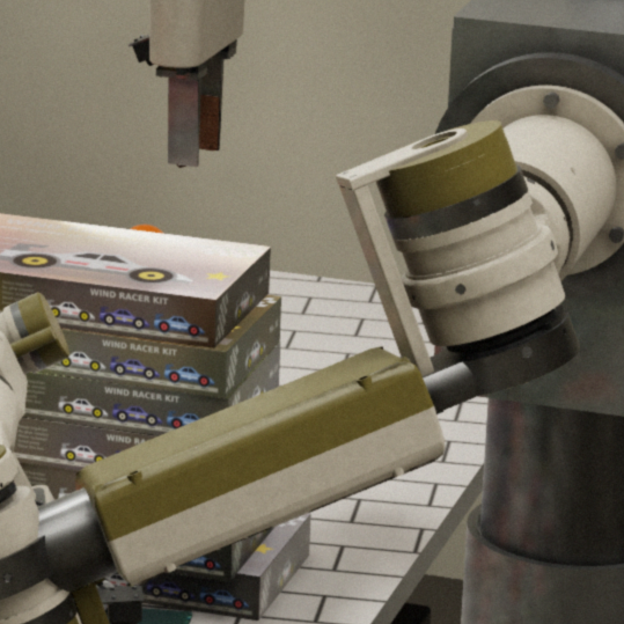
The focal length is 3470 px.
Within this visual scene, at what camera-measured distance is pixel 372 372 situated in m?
2.099

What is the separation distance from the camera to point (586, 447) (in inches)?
97.99

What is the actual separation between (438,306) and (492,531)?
18.83 inches

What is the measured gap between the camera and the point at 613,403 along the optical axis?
7.875 feet

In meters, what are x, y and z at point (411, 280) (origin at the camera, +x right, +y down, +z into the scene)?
(0.061, -0.019, 2.123)

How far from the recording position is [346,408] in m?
2.092

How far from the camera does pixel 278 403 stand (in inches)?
82.94

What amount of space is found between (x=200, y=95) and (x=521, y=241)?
0.934 m

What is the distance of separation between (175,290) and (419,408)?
73.4cm

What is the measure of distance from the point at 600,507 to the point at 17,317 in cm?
44.3

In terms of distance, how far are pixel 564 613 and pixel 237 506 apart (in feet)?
1.651

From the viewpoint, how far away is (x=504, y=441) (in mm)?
2521

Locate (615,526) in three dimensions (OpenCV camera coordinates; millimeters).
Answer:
(219, 155, 2513)

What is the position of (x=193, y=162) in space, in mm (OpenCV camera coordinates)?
(-101, -127, 2961)

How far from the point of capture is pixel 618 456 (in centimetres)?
249.5

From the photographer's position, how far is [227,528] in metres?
2.083

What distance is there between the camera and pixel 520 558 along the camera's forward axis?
99.35 inches
